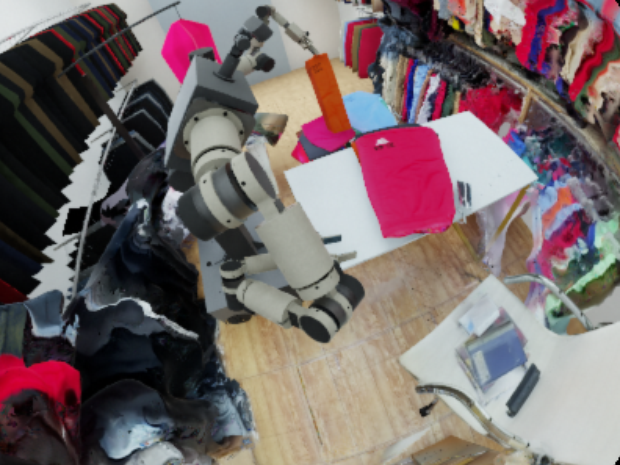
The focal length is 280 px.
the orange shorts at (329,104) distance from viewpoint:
130.5 cm
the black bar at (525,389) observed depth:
63.4 cm
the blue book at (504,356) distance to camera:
71.3 cm
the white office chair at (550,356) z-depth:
66.7 cm
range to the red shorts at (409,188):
85.1 cm
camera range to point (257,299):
57.3 cm
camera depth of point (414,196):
83.2 cm
